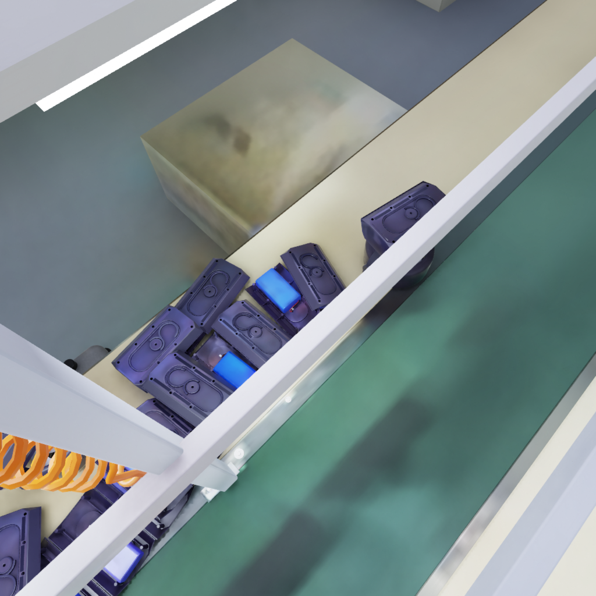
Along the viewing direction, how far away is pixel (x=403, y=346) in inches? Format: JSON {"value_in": 38.6}
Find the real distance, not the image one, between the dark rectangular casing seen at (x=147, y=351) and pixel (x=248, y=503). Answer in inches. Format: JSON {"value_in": 14.3}
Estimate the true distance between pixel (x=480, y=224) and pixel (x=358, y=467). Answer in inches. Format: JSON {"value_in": 26.4}
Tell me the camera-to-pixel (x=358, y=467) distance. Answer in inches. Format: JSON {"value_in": 34.3}
